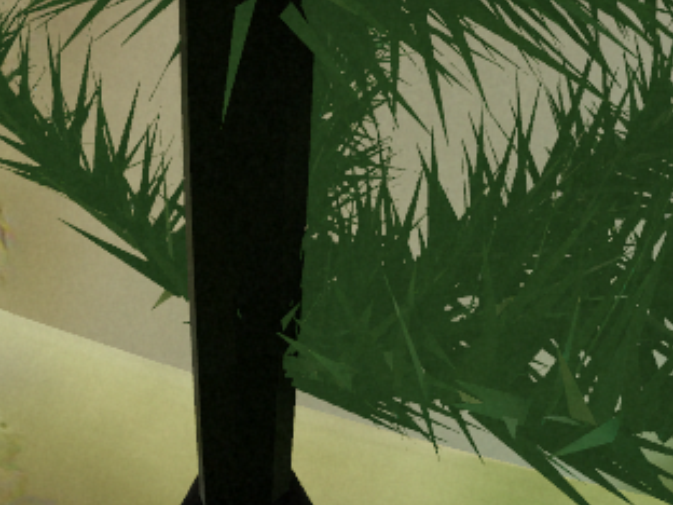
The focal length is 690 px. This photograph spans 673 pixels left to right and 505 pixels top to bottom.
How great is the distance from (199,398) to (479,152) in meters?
0.044

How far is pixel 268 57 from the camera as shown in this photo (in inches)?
2.11

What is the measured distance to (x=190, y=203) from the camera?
6.1cm

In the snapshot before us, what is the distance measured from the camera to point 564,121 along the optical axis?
85mm

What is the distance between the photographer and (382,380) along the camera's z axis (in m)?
0.063

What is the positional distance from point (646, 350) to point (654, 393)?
0.069 feet

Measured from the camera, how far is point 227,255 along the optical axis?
0.062 m

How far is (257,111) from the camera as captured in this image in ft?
0.182

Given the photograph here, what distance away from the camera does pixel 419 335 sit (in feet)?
0.230

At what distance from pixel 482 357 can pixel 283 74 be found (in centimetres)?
2.7

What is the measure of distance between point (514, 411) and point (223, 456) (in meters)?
0.038

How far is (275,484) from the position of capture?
7.9cm

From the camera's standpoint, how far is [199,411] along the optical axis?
0.074 meters

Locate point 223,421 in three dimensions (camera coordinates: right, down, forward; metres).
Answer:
(-0.012, 0.018, 0.072)

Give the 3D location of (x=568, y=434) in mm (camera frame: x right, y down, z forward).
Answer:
(20, 15, 55)

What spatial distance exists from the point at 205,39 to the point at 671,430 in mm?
47

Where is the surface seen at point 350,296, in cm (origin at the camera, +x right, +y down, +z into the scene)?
(0.1, 0.4, 6.8)
